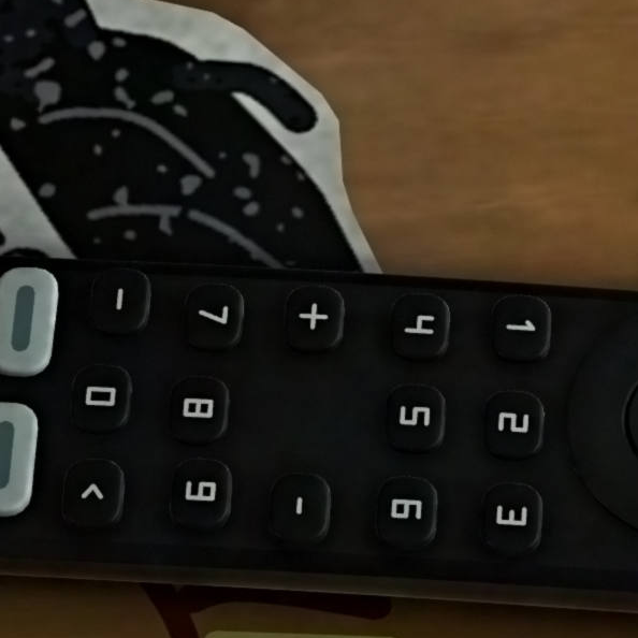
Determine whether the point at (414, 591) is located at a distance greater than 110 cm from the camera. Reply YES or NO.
NO

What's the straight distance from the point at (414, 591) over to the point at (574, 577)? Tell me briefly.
Estimated: 2 cm.

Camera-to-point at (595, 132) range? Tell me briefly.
54 cm, roughly.

